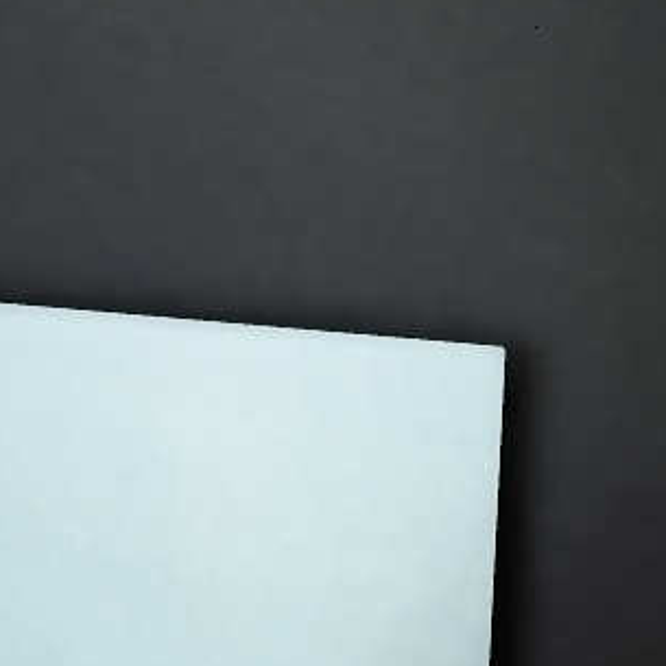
[INFO] measured distance pixel x=306, y=496 to pixel x=529, y=311 (centimeters): 4.7
[INFO] pixel x=70, y=509 depth (from camera) (centimeters): 19.8
[INFO] pixel x=498, y=496 depth (centimeters): 20.7
[INFO] depth of pixel x=84, y=629 (centimeters): 19.2
[INFO] camera depth of pixel x=529, y=311 (centimeters): 21.8
[INFO] lens-to-pixel x=306, y=496 distance (centimeters): 20.0
[INFO] pixel x=31, y=245 range from camera (centimeters): 22.0
